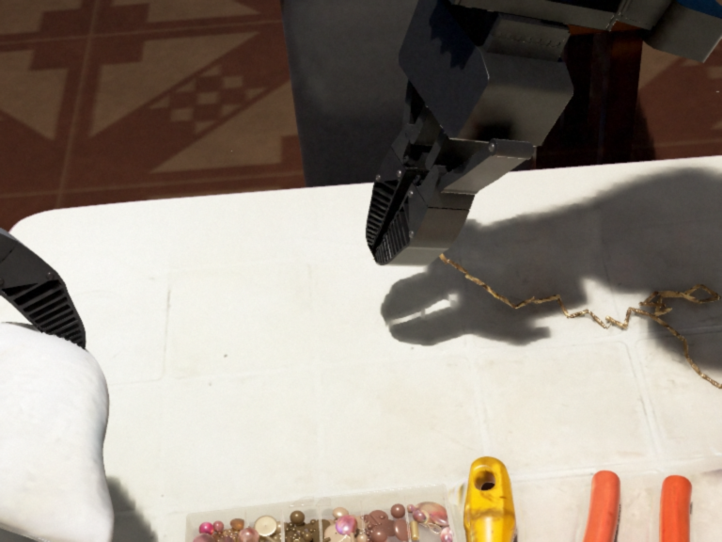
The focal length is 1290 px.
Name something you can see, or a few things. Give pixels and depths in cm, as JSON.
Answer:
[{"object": "orange pliers", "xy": [599, 524], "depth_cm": 65.4}, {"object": "yellow screwdriver", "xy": [500, 523], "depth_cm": 65.4}, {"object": "gold link chain", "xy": [628, 312], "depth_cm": 77.3}]

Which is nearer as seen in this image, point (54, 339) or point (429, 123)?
point (54, 339)

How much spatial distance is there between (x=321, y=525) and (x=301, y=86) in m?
0.353

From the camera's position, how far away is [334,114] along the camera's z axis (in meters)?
0.923

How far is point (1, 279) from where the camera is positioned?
1.789ft

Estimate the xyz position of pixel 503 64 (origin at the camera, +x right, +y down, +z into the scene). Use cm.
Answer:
(6.9, -10.0, 62.7)

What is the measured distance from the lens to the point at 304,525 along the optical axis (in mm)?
684

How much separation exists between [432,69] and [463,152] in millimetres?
50

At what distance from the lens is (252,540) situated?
0.669m

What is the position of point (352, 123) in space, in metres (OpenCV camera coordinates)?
(-0.006, -0.106, 0.930)

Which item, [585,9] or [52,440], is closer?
[52,440]

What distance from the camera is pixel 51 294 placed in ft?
1.856

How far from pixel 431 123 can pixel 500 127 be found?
0.056 meters

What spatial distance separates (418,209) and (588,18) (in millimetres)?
133

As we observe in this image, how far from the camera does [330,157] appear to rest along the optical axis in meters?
0.953

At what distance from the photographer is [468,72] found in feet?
2.073

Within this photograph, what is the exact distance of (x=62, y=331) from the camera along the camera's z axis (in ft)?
1.865

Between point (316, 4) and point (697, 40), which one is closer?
point (697, 40)
